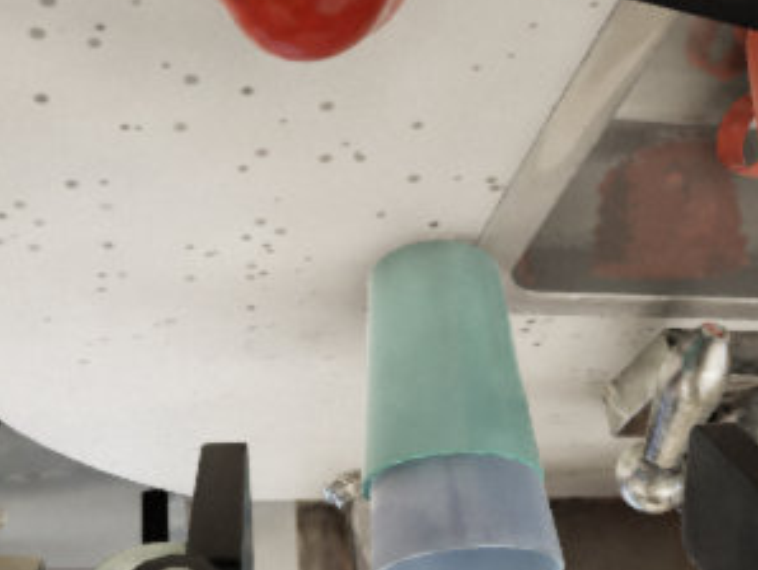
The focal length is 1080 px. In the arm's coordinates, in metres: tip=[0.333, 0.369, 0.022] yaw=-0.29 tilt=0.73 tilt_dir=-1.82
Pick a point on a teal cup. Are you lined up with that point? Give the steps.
Teal cup: at (441, 385)
Where the gripper would land, going straight down: (385, 1)
Gap right in the image ≈ 0.014 m
Gap up in the image ≈ -0.083 m
Image right, in the arm's axes = (cos(yaw), sin(yaw)) = (cos(-0.29), sin(-0.29)) = (0.958, -0.286)
Image up, in the arm's axes = (-sin(yaw), cos(yaw)) = (0.286, 0.958)
Move = gap right * image right + gap up * image up = 0.014 * (0.958, -0.286) + (-0.083) * (0.286, 0.958) = (-0.010, -0.084) m
Target = tip + move = (0.333, 0.369) + (-0.010, -0.084) = (0.323, 0.285) m
Distance to move = sqrt((-0.010)^2 + (-0.084)^2) = 0.085 m
Lined up (within 0.02 m)? 0.085 >= 0.02, so no
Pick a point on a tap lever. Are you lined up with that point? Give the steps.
Tap lever: at (654, 487)
Where the gripper would land, going straight down: (385, 1)
Gap right in the image ≈ 0.094 m
Gap up in the image ≈ -0.171 m
Image right, in the arm's axes = (cos(yaw), sin(yaw)) = (cos(-0.29), sin(-0.29)) = (0.958, -0.286)
Image up, in the arm's axes = (-sin(yaw), cos(yaw)) = (0.286, 0.958)
Move = gap right * image right + gap up * image up = 0.094 * (0.958, -0.286) + (-0.171) * (0.286, 0.958) = (0.041, -0.191) m
Target = tip + move = (0.333, 0.369) + (0.041, -0.191) = (0.374, 0.178) m
Distance to move = sqrt(0.041^2 + (-0.191)^2) = 0.195 m
Lined up (within 0.02 m)? 0.195 >= 0.02, so no
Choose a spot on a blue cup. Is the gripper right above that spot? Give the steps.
Blue cup: at (436, 538)
Where the gripper would land, going straight down: (385, 1)
Gap right in the image ≈ 0.007 m
Gap up in the image ≈ -0.083 m
Image right, in the arm's axes = (cos(yaw), sin(yaw)) = (cos(-0.29), sin(-0.29)) = (0.958, -0.286)
Image up, in the arm's axes = (-sin(yaw), cos(yaw)) = (0.286, 0.958)
Move = gap right * image right + gap up * image up = 0.007 * (0.958, -0.286) + (-0.083) * (0.286, 0.958) = (-0.017, -0.082) m
Target = tip + move = (0.333, 0.369) + (-0.017, -0.082) = (0.316, 0.287) m
Distance to move = sqrt((-0.017)^2 + (-0.082)^2) = 0.084 m
Lined up (within 0.02 m)? 0.084 >= 0.02, so no
